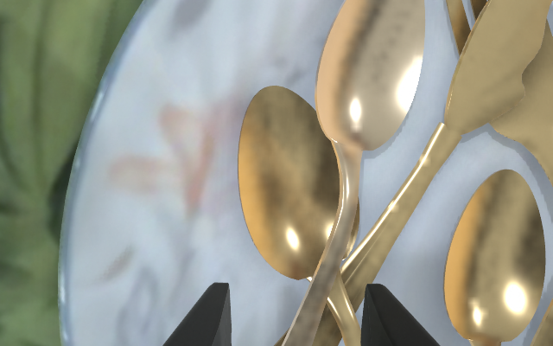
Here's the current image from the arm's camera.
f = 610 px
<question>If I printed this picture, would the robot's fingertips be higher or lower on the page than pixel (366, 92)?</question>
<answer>lower</answer>
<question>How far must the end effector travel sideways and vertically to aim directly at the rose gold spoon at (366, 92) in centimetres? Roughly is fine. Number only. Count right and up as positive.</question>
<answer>(+2, +1)</answer>
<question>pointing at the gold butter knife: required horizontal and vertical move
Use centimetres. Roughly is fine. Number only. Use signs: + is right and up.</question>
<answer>(+6, +2)</answer>
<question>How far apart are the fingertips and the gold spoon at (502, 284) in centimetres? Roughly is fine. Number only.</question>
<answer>11</answer>
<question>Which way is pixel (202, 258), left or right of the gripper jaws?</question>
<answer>left</answer>
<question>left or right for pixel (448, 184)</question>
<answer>right</answer>
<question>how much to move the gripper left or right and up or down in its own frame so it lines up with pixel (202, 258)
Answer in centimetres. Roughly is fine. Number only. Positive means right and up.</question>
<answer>(-2, -3)</answer>
